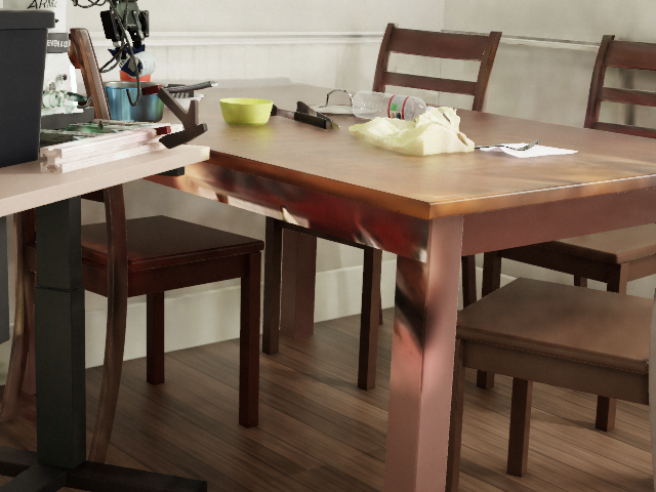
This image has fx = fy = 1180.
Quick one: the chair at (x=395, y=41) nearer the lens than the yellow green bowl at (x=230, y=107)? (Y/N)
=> N
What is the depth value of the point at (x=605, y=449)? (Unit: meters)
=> 2.83 m
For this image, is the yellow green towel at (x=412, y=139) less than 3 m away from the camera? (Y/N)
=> Y
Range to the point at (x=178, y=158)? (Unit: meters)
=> 2.06 m
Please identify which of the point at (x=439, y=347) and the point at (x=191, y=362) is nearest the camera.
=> the point at (x=439, y=347)
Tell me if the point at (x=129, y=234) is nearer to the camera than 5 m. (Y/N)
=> Y
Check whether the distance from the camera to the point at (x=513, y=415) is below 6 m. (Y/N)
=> Y
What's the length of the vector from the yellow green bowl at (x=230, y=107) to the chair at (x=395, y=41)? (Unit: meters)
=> 1.10 m
